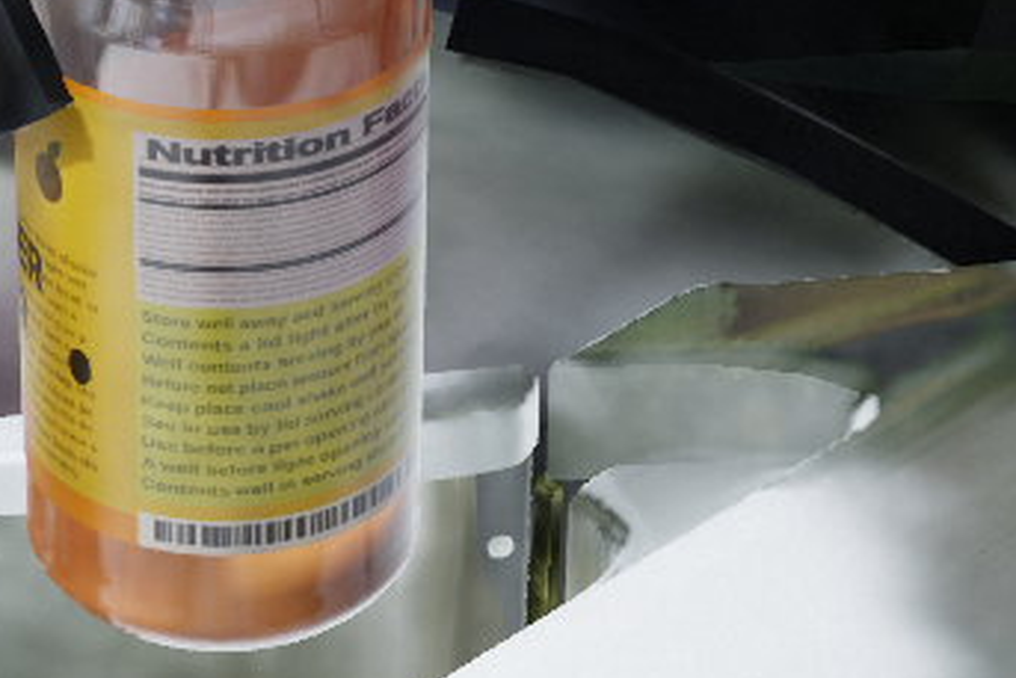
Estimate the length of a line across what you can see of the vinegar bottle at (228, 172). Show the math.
Real span ≈ 6.9 cm
Endpoints: (14, 177), (425, 168)
Apparent span = √((425 − 14)² + (177 − 168)²) = 411 px
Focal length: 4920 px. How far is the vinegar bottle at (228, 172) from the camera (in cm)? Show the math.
Distance = focal length × real span / apparent span = 4920 × 6.9 / 411 = 82.6 cm
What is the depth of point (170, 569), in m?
0.840
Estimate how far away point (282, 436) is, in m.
0.825
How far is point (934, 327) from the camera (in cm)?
111.1
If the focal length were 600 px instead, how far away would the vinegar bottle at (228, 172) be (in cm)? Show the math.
Distance = focal length × real span / apparent span = 600 × 6.9 / 411 = 10.1 cm
